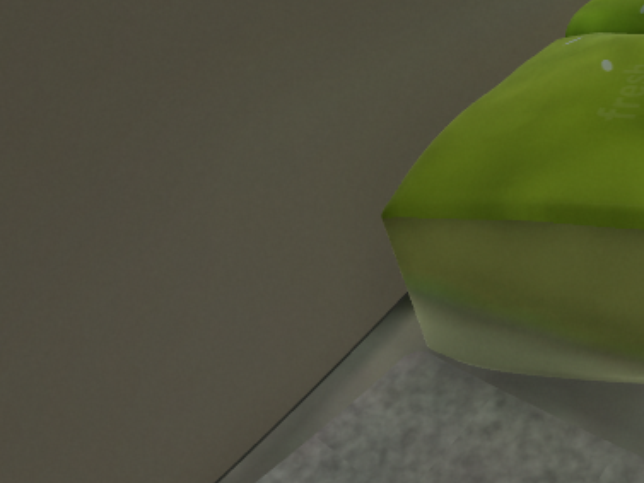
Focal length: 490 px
- larger camera distance the point at (547,261) or the point at (443,343): The point at (443,343).
- depth to the point at (499,331): 109 millimetres.
- farther of the point at (463,381) and the point at (585,98): The point at (463,381).
- the point at (581,75) z-depth: 112 millimetres.
- the point at (643,98) depth estimate: 92 millimetres.
- the point at (443,343) to the point at (499,331) straight line: 19 millimetres.
